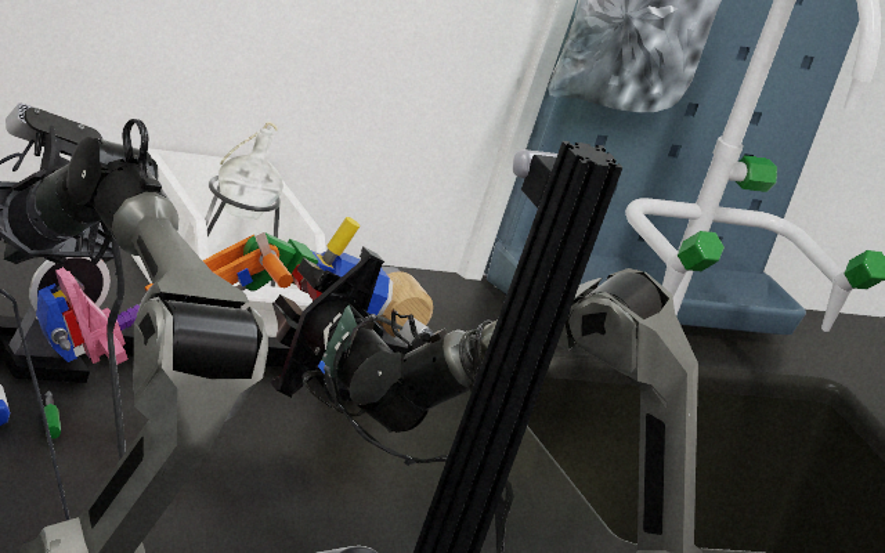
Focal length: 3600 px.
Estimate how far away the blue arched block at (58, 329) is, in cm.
369.4
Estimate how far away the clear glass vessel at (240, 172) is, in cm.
385.7
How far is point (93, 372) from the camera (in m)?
3.68
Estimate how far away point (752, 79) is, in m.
4.03
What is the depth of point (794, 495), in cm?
431.4
